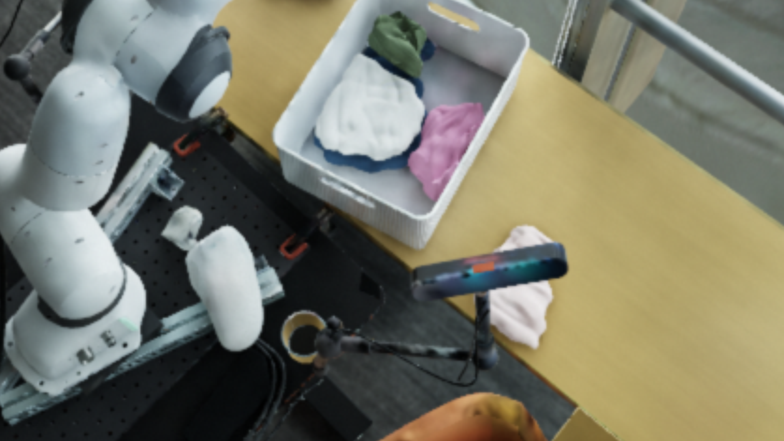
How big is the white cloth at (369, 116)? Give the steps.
Real span ≈ 16.4 cm
Edges: (331, 92), (411, 143)
Span in the image = √((411 - 331)² + (143 - 92)²) = 95 px
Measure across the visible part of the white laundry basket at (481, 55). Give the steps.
Real span ≈ 30.4 cm
Edges: (320, 58), (480, 148)
Span in the image = √((480 - 320)² + (148 - 58)²) = 184 px
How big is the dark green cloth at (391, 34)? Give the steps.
Real span ≈ 9.5 cm
Edges: (374, 23), (420, 54)
Span in the image = √((420 - 374)² + (54 - 23)²) = 55 px
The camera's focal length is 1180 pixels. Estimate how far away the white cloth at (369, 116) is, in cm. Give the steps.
Depth = focal length · real span / span in the image = 1180 · 16.4 / 95 = 203.7 cm
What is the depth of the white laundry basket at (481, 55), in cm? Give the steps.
Depth = focal length · real span / span in the image = 1180 · 30.4 / 184 = 195.0 cm
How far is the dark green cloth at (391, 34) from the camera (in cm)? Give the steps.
Depth = focal length · real span / span in the image = 1180 · 9.5 / 55 = 203.8 cm
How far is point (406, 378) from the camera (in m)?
2.592
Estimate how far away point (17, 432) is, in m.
1.805
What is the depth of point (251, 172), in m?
2.007
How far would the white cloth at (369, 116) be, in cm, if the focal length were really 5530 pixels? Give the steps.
Depth = focal length · real span / span in the image = 5530 · 16.4 / 95 = 954.7 cm
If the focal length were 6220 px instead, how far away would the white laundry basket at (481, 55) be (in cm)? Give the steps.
Depth = focal length · real span / span in the image = 6220 · 30.4 / 184 = 1027.7 cm
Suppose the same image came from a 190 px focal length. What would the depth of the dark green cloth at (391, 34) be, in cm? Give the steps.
Depth = focal length · real span / span in the image = 190 · 9.5 / 55 = 32.8 cm
